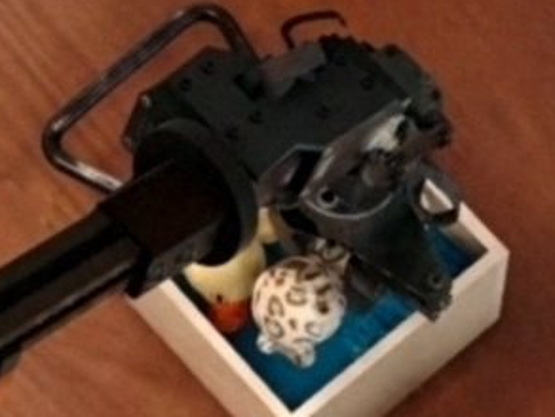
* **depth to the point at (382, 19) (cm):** 119.5
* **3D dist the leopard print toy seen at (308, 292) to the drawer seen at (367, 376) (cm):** 4.8
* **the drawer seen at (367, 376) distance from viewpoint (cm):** 105.9
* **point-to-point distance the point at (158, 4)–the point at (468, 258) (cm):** 20.4
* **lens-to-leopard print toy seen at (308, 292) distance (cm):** 103.4
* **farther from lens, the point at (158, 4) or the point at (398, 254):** point at (158, 4)
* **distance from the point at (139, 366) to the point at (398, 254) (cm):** 18.3
